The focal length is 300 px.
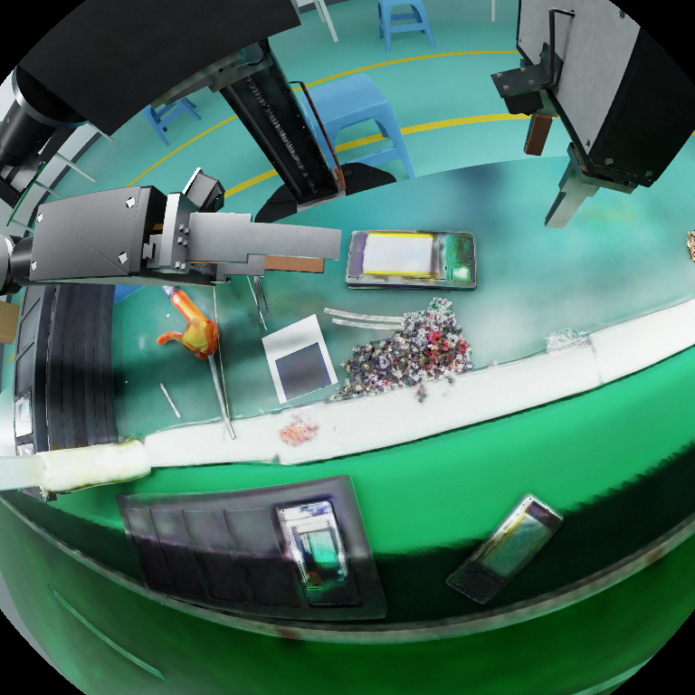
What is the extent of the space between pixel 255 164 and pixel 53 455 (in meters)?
1.771

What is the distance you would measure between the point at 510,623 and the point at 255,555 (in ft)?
1.290

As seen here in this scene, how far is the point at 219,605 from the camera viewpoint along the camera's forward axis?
1.149 ft

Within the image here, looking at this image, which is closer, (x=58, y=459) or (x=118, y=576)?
(x=58, y=459)

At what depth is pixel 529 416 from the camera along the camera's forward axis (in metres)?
0.325

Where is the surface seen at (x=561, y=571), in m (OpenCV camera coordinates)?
(0.305, 0.319, 0.263)

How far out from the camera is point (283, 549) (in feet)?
1.135

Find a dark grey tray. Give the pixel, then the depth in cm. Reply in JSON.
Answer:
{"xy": [196, 563], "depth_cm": 37.4}

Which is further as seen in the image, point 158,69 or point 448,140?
point 448,140

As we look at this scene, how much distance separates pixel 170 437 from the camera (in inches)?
16.65

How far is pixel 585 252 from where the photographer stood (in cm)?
31.3

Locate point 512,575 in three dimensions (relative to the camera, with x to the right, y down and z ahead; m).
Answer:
(0.223, 0.308, 0.279)

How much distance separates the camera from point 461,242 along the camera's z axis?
34.5 centimetres

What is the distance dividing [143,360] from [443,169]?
1407mm

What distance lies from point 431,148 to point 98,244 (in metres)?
1.572

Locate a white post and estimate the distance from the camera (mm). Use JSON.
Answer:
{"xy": [91, 462], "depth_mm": 318}

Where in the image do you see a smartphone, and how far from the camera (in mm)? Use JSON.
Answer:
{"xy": [448, 258], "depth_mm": 346}

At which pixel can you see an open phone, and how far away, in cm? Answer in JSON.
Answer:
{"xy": [324, 537], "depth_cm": 33.5}

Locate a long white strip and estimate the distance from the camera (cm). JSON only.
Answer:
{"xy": [357, 428], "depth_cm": 35.3}

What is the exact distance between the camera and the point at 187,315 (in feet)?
1.383

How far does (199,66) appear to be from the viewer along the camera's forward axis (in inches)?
9.06

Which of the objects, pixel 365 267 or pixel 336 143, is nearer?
pixel 365 267
